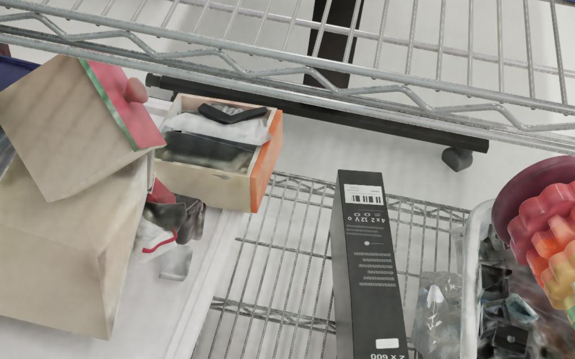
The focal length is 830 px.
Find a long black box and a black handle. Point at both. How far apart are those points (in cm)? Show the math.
Long black box: pixel (372, 259), depth ≈ 104.4 cm
Black handle: pixel (260, 112), depth ≈ 102.5 cm
Difference across the image ≈ 23.1 cm
Depth difference = 104.4 − 102.5 = 1.9 cm
Straight-line distance = √(difference across the image² + depth difference²) = √(23.1² + 1.9²) = 23.2 cm
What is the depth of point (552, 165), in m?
1.015
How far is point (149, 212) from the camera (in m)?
0.859
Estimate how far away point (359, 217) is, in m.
1.096
